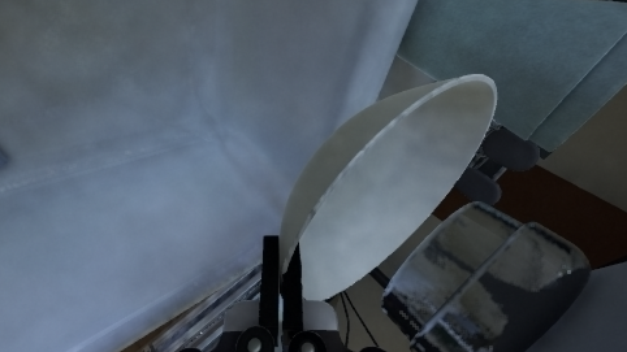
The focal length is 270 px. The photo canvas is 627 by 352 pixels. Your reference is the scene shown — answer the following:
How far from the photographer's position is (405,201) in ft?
0.640

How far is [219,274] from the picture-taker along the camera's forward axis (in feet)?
0.862

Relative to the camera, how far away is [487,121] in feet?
0.485

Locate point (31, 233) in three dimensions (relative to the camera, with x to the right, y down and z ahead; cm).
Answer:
(-27.6, 5.6, 22.9)

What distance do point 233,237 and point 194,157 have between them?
0.134 m

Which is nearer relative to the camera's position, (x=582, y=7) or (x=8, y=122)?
(x=582, y=7)

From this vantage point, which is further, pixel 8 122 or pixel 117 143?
pixel 117 143

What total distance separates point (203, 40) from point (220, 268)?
25.3 centimetres

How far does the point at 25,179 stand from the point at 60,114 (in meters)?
0.080

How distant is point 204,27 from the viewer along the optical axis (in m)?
0.292

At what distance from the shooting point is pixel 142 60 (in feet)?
0.895

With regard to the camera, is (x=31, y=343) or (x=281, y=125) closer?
(x=31, y=343)

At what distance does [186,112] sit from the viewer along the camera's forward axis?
342mm

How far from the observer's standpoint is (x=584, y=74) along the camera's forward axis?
170 millimetres

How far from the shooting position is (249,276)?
20.80 inches

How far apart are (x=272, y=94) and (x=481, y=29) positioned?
18.4cm

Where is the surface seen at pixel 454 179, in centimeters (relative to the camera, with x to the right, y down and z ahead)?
(8.7, 0.3, 18.3)
